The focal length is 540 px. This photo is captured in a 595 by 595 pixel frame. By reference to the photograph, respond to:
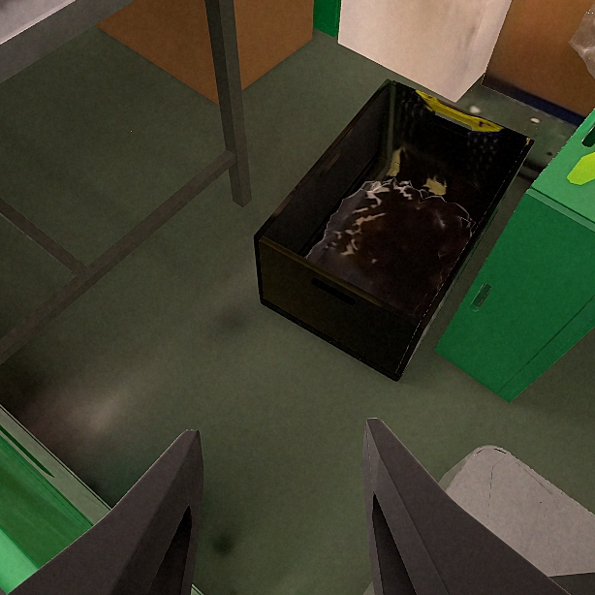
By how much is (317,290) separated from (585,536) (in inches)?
25.25

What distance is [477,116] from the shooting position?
4.267 ft

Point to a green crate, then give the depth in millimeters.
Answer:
[509, 333], 1059 millimeters

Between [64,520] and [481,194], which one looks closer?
[64,520]

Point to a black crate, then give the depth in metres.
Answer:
[342, 315], 1.155 metres

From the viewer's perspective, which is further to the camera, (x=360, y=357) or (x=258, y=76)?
(x=258, y=76)

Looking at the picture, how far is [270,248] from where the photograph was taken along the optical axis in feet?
3.636

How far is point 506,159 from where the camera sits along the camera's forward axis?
133.4 cm

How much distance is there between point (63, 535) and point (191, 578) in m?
0.240

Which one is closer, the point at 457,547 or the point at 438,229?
the point at 457,547

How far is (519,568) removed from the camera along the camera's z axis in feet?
0.203

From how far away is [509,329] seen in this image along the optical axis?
3.445ft

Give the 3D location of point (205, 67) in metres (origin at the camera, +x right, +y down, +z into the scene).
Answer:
(-0.276, -0.694, 1.616)

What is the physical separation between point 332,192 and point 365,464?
132.6cm

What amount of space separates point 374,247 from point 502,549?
1335 millimetres

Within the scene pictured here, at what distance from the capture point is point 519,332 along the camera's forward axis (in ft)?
3.393

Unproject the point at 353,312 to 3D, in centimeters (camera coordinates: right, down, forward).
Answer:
(11.6, 3.1, 111.8)

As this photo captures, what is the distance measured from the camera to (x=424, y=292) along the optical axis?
1319mm

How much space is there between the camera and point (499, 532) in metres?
0.868
